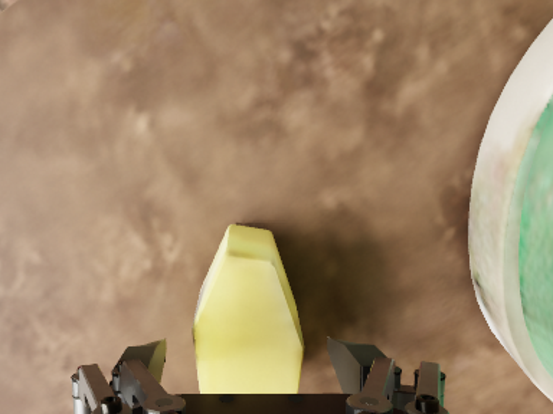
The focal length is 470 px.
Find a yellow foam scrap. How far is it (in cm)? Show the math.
Location: (228, 352)
Endpoints: (195, 309), (296, 309)
Apparent size = 296 - 195 = 101 px
Physical size ≈ 4.7 cm
Depth = focal length × physical size / apparent size = 470 × 4.7 / 101 = 21.9 cm
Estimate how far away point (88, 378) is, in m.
0.138
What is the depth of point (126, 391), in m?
0.151
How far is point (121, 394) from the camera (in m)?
0.160
